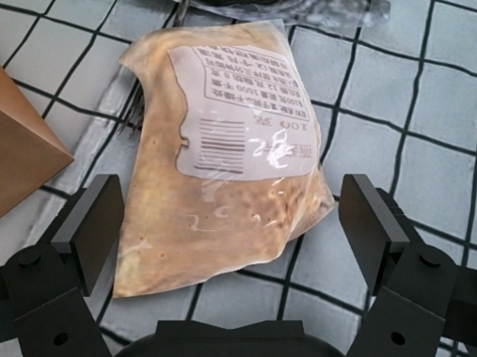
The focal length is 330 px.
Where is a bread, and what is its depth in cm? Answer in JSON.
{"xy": [246, 111], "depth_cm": 12.4}
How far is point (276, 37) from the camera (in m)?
0.178
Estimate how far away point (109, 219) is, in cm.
11.6
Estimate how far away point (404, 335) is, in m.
0.061
